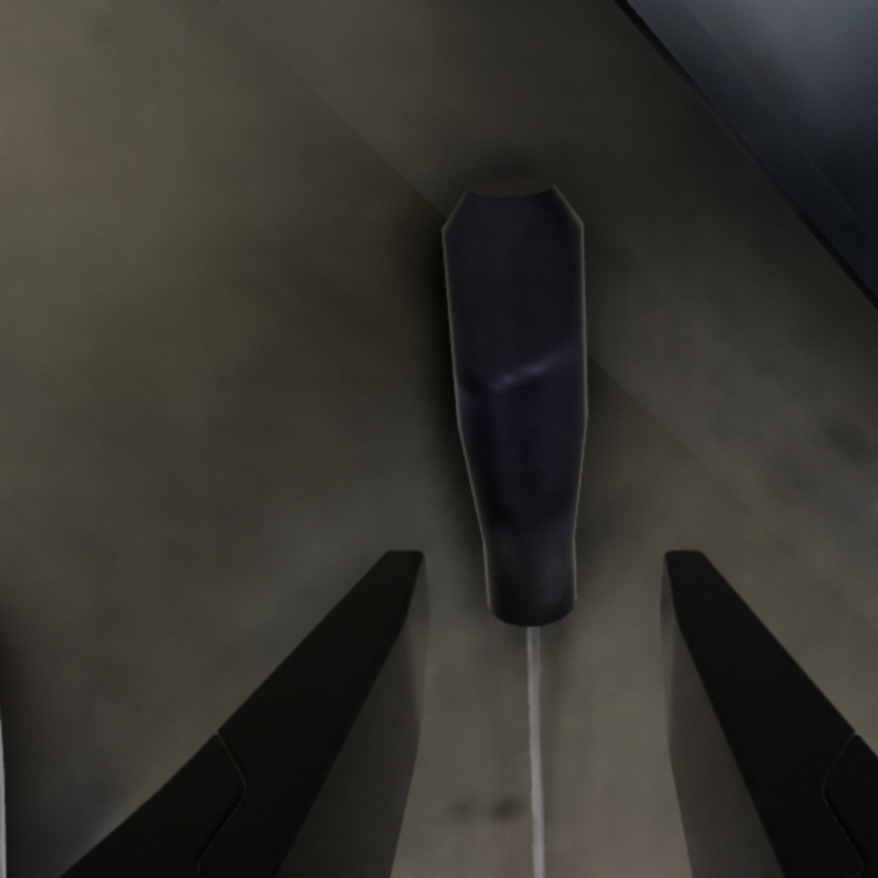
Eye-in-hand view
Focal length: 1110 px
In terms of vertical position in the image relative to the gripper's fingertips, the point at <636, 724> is further down.
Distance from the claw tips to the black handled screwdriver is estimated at 19 millimeters.
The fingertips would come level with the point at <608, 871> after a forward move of 22 millimeters.
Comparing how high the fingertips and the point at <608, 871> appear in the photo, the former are higher.
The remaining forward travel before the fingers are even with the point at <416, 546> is 22 millimeters.
